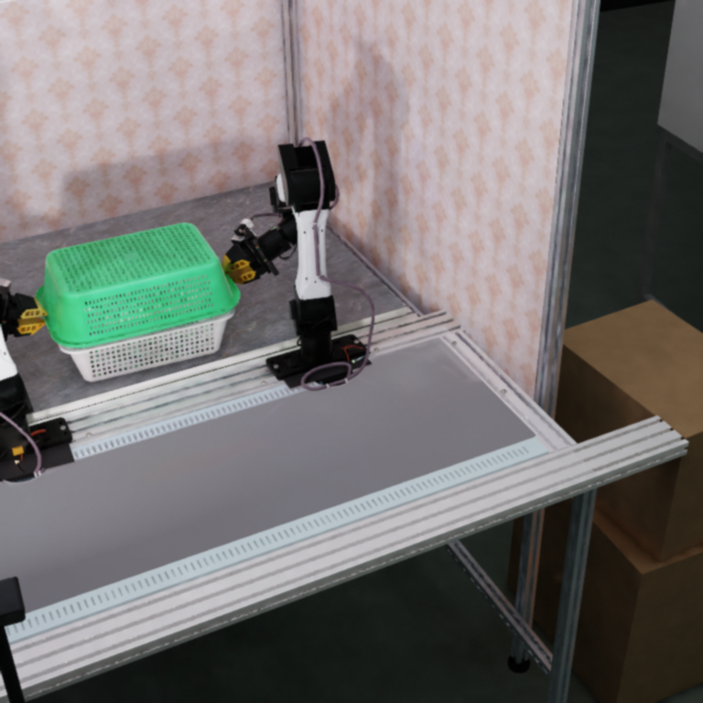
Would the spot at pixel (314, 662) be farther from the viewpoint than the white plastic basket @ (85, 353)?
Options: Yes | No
Yes
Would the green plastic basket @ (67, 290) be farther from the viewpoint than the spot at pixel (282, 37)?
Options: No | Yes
No
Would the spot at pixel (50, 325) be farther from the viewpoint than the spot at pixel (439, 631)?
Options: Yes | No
No
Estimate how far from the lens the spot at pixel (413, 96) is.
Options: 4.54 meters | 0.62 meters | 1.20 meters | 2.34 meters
2.34 meters
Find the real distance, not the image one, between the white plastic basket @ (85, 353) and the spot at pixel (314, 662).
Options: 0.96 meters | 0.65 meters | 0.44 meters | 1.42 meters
0.96 meters
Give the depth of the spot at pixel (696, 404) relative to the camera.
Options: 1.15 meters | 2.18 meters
2.18 meters
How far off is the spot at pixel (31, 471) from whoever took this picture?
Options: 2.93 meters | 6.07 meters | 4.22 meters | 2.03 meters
2.03 meters
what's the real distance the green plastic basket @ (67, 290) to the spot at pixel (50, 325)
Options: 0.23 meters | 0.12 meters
0.12 meters
